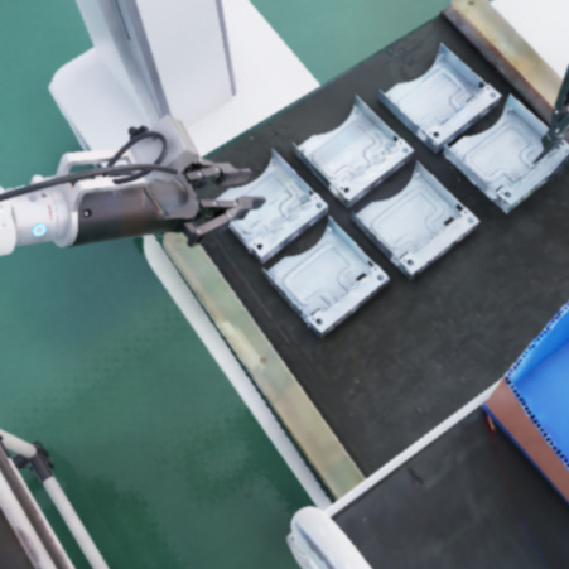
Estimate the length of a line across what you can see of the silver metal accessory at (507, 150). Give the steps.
Physical size: about 11.6 cm
Edge pixels: (475, 185), (538, 118)
Size in pixels = sqrt((538 - 475)^2 + (185 - 118)^2) = 92 px
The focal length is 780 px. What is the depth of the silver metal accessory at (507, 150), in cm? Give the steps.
Distance from the camera = focal length * physical size / size in pixels = 780 * 11.6 / 92 = 98.3 cm
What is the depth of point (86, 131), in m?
1.703
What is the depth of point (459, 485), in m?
0.694
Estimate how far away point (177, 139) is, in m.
0.745
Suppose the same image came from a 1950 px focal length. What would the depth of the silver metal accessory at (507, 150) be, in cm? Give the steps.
Distance from the camera = focal length * physical size / size in pixels = 1950 * 11.6 / 92 = 245.9 cm
